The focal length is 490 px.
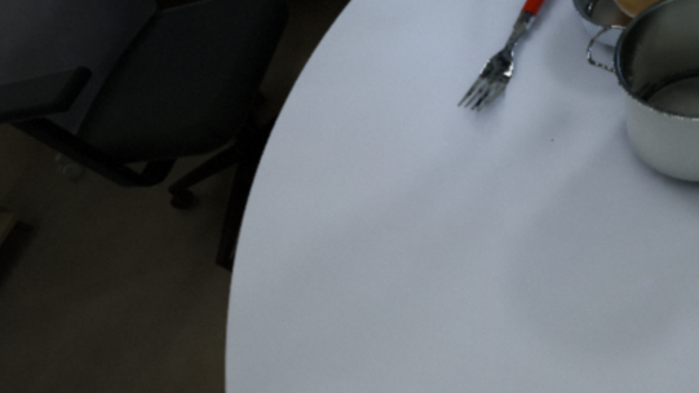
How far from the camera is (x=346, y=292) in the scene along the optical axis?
35.3 cm

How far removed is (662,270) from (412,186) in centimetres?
18.3

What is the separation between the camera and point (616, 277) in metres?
0.254

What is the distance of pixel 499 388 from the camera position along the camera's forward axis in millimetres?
264

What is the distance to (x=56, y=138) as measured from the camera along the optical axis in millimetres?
1109

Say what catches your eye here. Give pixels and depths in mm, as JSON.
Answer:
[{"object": "red handled fork", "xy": [534, 1], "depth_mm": 381}]

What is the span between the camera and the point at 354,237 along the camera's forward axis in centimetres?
37.4

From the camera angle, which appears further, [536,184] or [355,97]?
[355,97]

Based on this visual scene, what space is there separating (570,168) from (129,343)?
1536 millimetres

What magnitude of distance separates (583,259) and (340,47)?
334 millimetres

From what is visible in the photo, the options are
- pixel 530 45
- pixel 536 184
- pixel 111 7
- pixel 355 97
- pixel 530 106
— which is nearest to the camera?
pixel 536 184

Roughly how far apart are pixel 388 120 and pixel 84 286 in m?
1.681

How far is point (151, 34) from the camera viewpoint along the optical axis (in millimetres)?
1450

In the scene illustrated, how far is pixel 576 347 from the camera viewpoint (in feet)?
0.820

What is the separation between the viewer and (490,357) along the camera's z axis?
0.901 feet

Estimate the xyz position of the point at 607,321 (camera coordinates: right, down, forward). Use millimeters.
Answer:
(143, 69, 247)

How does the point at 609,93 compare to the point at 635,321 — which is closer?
the point at 635,321

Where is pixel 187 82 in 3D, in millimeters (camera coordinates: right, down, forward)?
(-337, -259, 1226)
